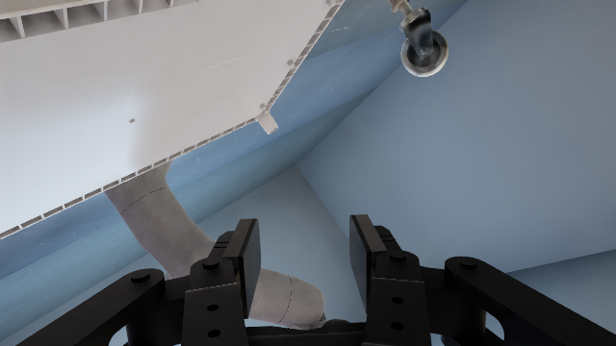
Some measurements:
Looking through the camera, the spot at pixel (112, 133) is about 33 centimeters away.
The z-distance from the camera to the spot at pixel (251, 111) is 52 centimeters.
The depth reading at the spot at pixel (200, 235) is 76 centimeters.
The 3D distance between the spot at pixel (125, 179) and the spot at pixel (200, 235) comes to 33 centimeters.
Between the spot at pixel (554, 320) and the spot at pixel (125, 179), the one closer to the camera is the spot at pixel (554, 320).
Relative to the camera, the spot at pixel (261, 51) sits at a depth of 37 centimeters.
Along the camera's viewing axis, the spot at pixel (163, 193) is 79 centimeters out.
